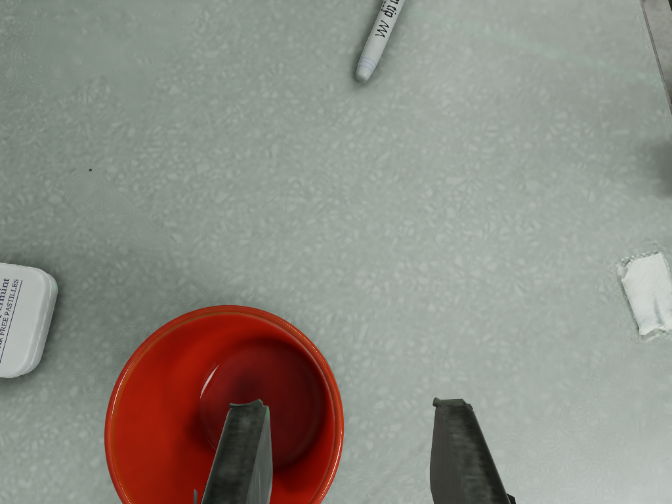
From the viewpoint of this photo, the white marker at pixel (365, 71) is 28.9 cm away.
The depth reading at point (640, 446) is 25.1 cm.
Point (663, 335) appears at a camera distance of 26.2 cm.
